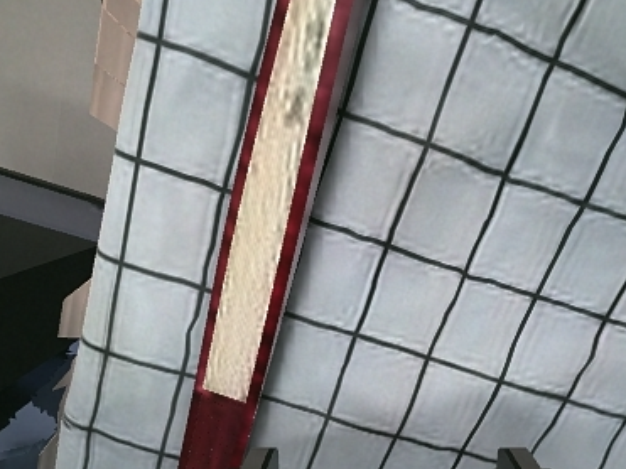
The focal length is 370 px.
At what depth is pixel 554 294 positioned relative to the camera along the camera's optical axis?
161mm

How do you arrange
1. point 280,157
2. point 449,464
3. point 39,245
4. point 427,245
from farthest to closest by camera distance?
point 39,245, point 449,464, point 427,245, point 280,157

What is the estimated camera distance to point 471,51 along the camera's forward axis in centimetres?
14.5

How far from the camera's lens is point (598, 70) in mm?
139

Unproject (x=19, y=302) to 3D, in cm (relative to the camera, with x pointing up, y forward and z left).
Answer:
(-7.6, 44.0, 30.5)

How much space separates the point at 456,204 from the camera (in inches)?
6.21

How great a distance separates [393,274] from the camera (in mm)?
169

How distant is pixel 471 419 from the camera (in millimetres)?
176

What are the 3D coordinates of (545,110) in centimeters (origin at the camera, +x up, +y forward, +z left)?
(5.2, 14.5, -9.9)

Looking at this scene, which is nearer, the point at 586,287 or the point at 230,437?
the point at 586,287

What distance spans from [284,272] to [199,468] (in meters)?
0.117

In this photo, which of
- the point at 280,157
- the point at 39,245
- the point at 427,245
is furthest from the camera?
the point at 39,245

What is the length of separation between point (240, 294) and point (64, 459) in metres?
0.152

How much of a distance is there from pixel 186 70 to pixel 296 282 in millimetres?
99

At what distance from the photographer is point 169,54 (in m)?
0.162

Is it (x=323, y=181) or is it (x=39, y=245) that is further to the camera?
(x=39, y=245)

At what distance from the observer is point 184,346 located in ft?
0.622

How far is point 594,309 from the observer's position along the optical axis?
0.523 ft

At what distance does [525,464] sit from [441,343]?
0.300ft

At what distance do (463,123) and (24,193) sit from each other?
80.4cm

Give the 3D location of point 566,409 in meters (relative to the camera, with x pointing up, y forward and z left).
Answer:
(-0.091, 0.168, -0.133)

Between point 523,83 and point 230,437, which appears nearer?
point 523,83

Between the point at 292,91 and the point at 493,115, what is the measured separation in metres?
0.083
